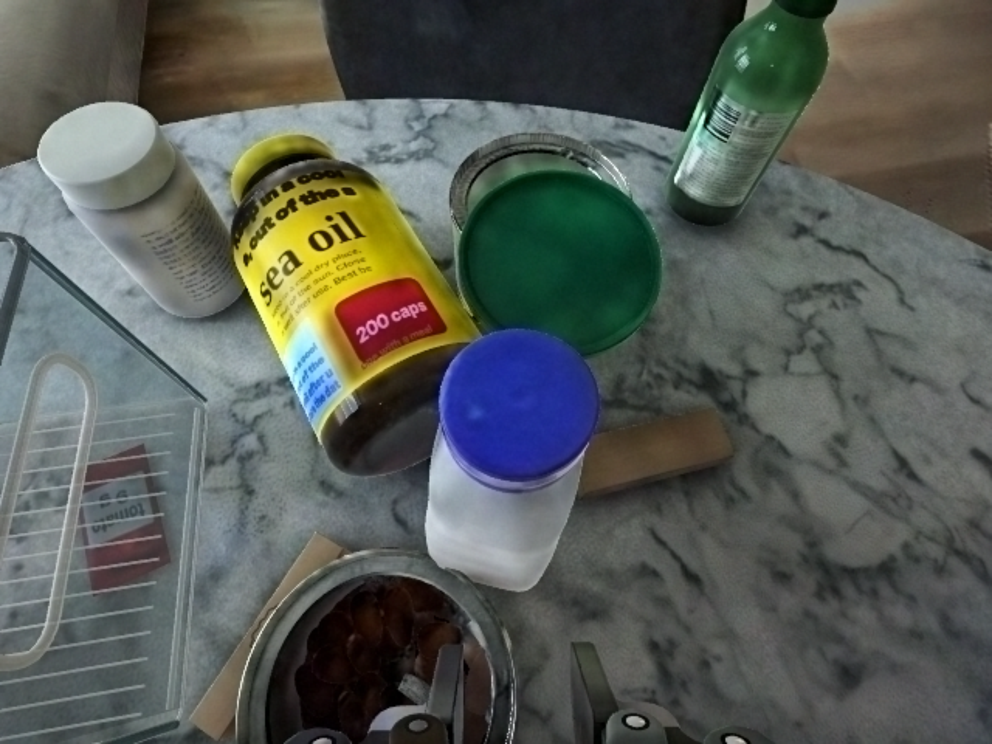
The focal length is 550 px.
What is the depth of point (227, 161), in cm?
34.2
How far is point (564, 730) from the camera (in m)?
0.219
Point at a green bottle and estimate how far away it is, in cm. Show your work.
Position in the image: (749, 82)
Edge pixels: (707, 83), (795, 127)
Size in the image = √((795 − 707)² + (127 − 83)²) = 98 px
Real size ≈ 4.9 cm
Depth = focal length × real size / size in the image = 550 × 4.9 / 98 = 27.5 cm
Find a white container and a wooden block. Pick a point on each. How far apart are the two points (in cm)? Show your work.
White container: at (186, 251), depth ≈ 25.4 cm
Wooden block: at (673, 434), depth ≈ 25.8 cm
Gap in the image plane ≈ 24.2 cm
Depth gap = 25.8 − 25.4 = 0.4 cm
Total distance = √(gap in the image plane² + depth gap²) = √(24.2² + 0.4²) = 24.2 cm
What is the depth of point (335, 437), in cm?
20.2
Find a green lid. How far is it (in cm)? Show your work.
Position in the image: (580, 287)
Edge pixels: (462, 232), (660, 287)
Size in the image = √((660 − 462)² + (287 − 232)²) = 205 px
Real size ≈ 8.6 cm
Depth = focal length × real size / size in the image = 550 × 8.6 / 205 = 23.1 cm
